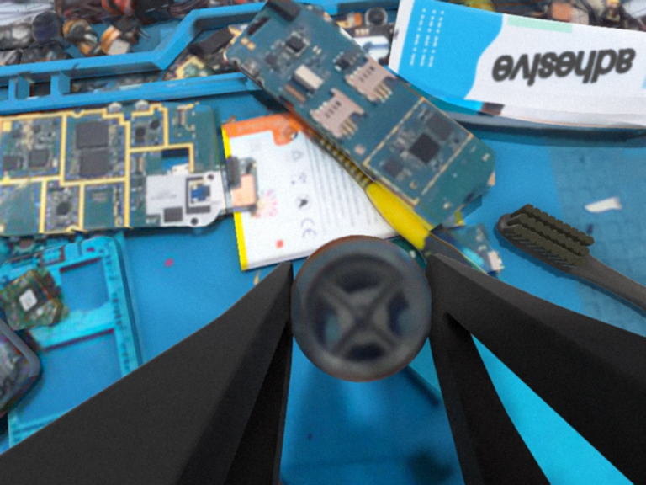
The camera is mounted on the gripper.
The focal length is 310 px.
Give the along-axis distance from the fingertip plane to the long blue-green circuit board at (332, 98). [mm] Number only.
74
Measure the sideways offset of the long blue-green circuit board at (332, 98) from the jaws. [mm] Number only. Count right as positive.
-5
